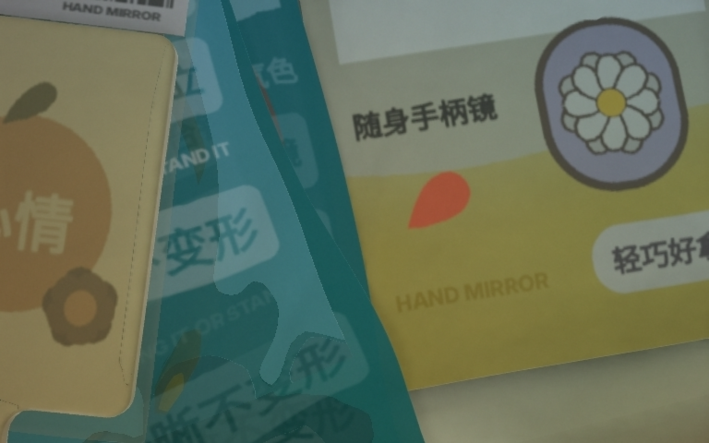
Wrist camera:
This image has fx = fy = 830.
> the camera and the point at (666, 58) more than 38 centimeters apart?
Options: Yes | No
No
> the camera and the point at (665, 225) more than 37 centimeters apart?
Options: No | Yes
No
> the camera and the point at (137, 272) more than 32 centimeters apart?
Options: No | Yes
No
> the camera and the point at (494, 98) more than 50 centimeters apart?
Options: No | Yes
No
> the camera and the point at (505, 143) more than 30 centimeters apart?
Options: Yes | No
No
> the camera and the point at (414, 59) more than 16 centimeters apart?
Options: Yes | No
Yes
